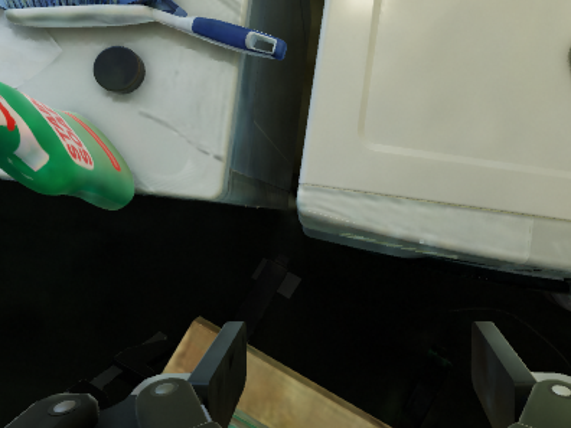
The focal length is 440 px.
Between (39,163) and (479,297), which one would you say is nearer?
(39,163)

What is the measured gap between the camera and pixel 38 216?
4.983ft

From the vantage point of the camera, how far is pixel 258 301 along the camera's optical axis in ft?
4.479

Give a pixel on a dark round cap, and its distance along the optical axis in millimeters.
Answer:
[114,74], 498 millimeters

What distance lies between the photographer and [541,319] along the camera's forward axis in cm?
136.9

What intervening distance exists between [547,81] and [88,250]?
1425 millimetres

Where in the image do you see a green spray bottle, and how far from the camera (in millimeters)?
(45, 141), 377 millimeters

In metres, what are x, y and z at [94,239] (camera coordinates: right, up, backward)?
(-0.580, -0.073, -1.503)

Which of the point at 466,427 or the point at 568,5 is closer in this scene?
the point at 568,5

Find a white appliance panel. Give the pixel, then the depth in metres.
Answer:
[470, 237], 0.394 metres

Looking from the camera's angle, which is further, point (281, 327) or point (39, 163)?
point (281, 327)

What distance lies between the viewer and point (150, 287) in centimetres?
148.9

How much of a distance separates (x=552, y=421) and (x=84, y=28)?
0.569 m

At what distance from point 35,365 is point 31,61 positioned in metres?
1.273

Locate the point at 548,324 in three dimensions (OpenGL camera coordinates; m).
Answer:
(0.865, -0.363, -1.367)

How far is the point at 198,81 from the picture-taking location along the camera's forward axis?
0.500m

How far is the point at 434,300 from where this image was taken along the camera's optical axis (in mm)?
1402

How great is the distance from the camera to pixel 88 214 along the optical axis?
4.933 ft

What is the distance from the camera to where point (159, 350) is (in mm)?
730

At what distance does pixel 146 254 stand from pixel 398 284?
0.806m
